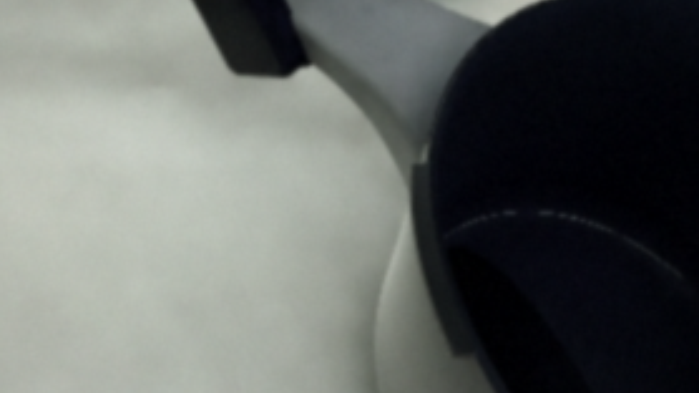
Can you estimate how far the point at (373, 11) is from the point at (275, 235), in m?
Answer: Around 0.081 meters
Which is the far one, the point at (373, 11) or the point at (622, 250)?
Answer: The point at (622, 250)
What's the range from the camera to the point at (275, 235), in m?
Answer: Around 0.168 meters
